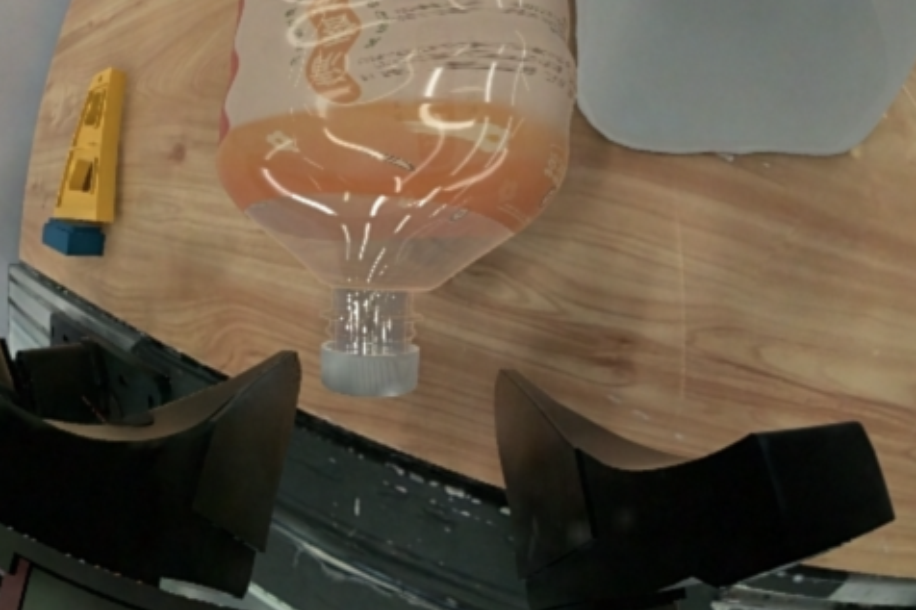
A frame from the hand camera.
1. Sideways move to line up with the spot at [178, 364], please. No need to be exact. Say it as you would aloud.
left five inches
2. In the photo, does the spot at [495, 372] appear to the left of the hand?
no
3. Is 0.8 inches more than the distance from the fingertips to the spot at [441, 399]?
no
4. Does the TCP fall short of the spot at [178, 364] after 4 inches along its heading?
no
